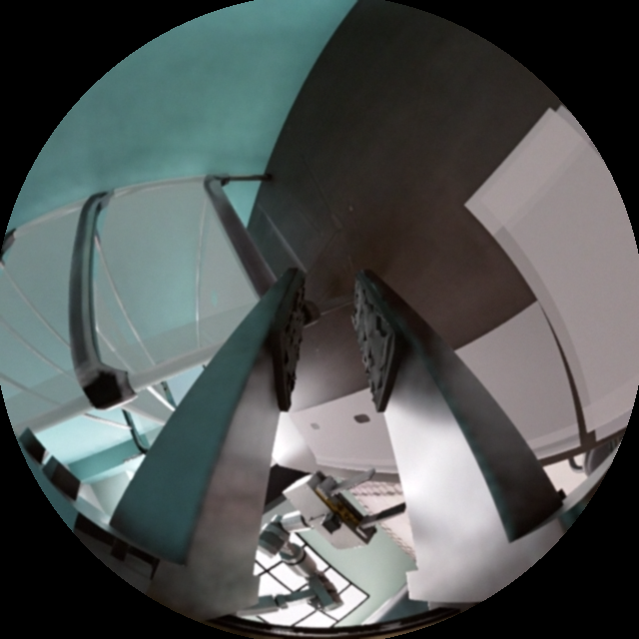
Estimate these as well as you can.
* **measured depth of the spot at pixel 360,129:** 19.3 centimeters
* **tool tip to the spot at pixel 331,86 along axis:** 21.5 centimeters
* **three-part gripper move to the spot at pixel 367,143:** Right: 4.9 centimeters, up: 12.8 centimeters and forward: 17.7 centimeters
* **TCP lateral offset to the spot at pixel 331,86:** Right: 1.0 centimeters
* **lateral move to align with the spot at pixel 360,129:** Right: 4.2 centimeters
